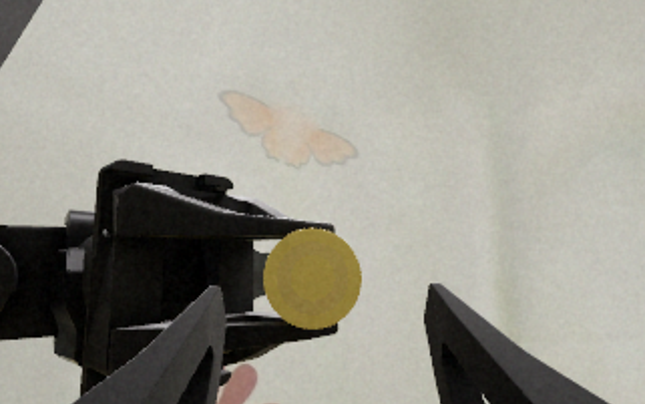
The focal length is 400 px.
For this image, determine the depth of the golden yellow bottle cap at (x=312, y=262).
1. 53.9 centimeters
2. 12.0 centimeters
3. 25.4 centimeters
2
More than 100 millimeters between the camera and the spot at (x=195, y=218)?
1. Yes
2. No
1
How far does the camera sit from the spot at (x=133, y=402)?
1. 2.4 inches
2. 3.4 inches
1
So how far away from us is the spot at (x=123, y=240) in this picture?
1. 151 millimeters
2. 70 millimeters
1
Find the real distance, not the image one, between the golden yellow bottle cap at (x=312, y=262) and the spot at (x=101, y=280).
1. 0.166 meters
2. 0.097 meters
2
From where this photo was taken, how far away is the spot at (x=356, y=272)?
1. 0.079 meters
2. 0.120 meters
2
